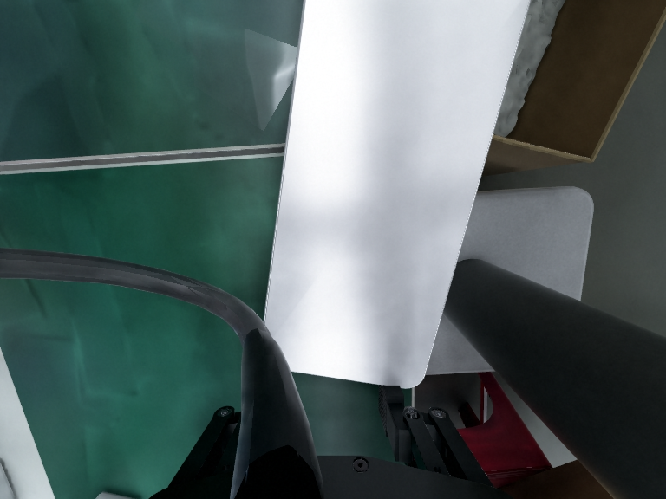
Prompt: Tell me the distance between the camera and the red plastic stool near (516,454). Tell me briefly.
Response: It's about 54.3 cm away.

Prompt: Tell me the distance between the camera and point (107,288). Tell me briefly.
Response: It's about 11.5 cm away.

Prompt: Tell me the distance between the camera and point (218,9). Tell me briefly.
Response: It's about 9.3 cm away.

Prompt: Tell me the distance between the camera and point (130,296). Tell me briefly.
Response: It's about 11.6 cm away.

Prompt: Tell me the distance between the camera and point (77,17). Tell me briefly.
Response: It's about 9.3 cm away.

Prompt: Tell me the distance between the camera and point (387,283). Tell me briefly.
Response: It's about 10.5 cm away.

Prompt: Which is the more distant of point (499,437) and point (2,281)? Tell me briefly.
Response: The farther one is point (499,437).

